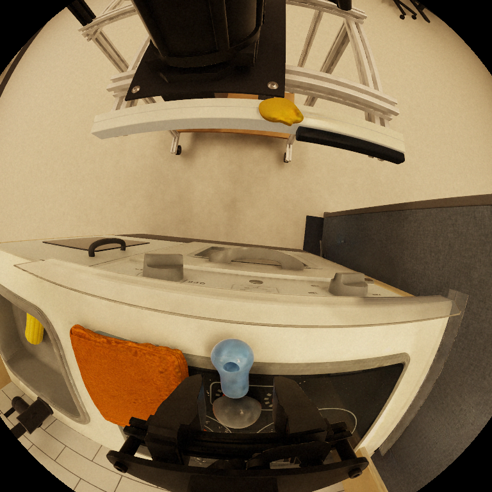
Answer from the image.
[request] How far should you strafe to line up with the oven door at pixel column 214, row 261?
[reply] 37 mm to the left
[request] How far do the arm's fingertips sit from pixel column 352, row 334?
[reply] 84 mm
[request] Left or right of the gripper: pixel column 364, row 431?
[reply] right
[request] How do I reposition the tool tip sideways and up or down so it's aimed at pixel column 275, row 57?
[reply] 30 mm to the right; 249 mm up
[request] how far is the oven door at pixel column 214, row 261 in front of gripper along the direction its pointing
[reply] 164 mm
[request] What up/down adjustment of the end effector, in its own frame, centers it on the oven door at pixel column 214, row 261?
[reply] 67 mm up
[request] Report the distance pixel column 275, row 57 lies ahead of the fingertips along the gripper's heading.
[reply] 21 mm
